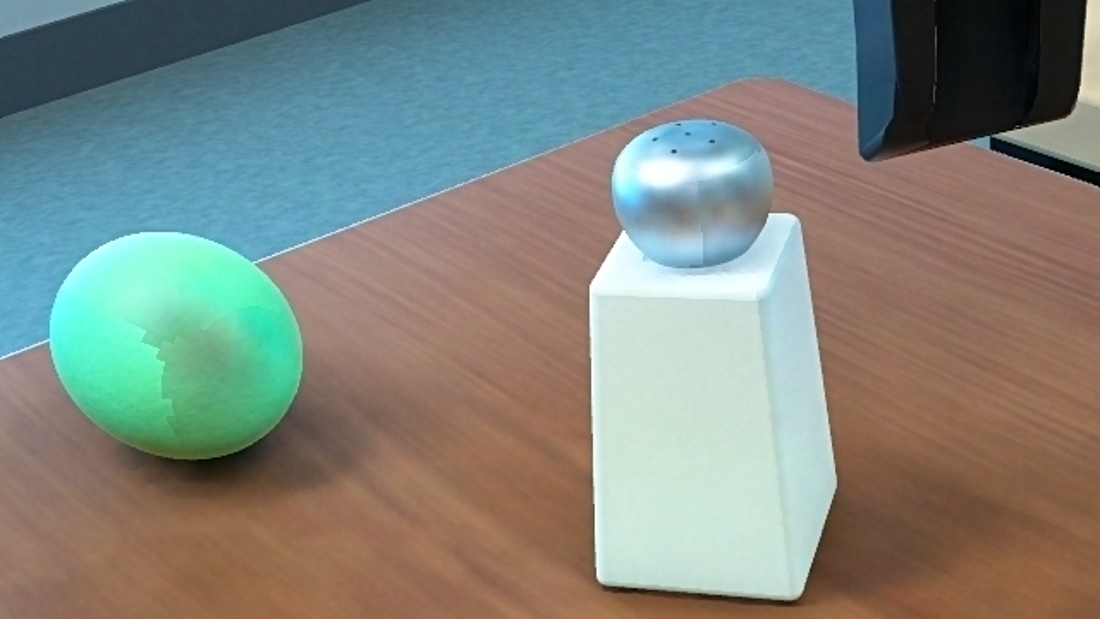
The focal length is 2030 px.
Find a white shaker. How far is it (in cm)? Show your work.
Pixel: (729, 487)
Edge pixels: (706, 120), (717, 594)
Size in pixels = sqrt((717 - 706)^2 + (594 - 120)^2) = 474 px
Actual size: about 7.8 cm
Distance from the camera = focal length * actual size / size in pixels = 2030 * 7.8 / 474 = 33.4 cm
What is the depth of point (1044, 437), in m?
0.37
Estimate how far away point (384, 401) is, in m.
0.41
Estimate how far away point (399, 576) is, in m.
0.35
